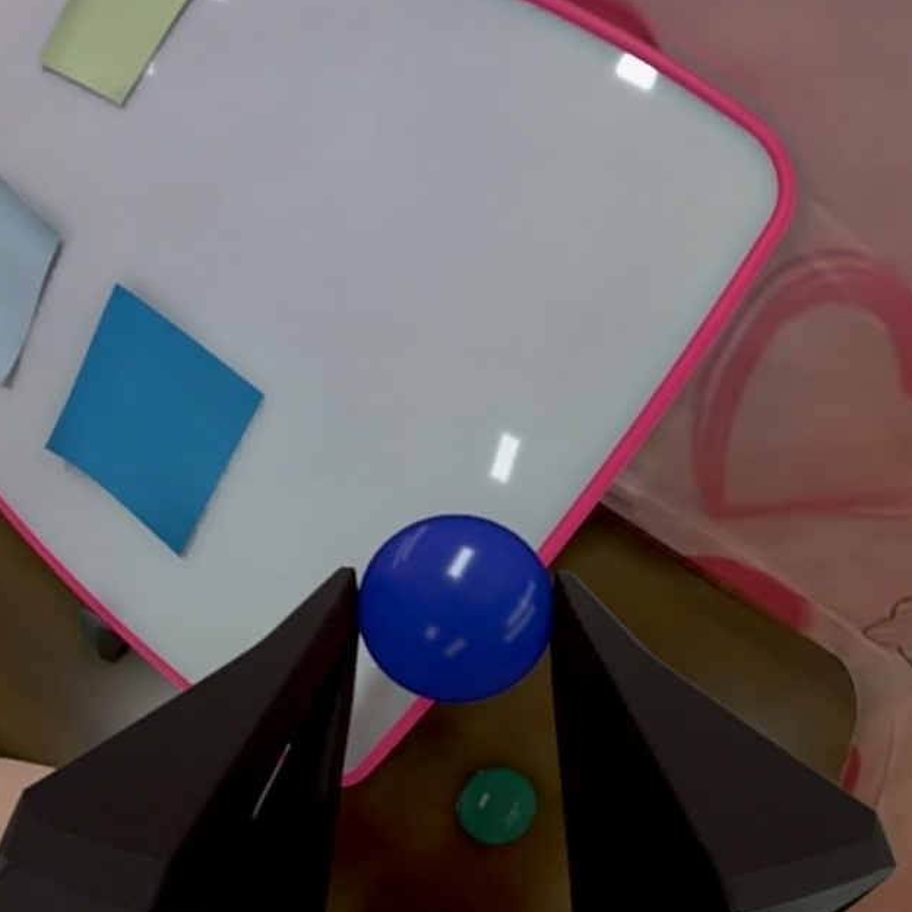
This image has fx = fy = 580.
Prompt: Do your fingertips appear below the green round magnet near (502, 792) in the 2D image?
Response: No

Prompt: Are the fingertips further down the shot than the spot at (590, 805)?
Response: No

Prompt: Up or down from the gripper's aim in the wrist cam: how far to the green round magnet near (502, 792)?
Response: Down by 18.3 cm

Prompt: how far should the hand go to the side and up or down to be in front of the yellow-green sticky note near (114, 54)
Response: Left by 14.3 cm, up by 13.3 cm

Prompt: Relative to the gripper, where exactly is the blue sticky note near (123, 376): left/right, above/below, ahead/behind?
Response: Left by 12.7 cm, up by 0.7 cm, forward by 9.7 cm

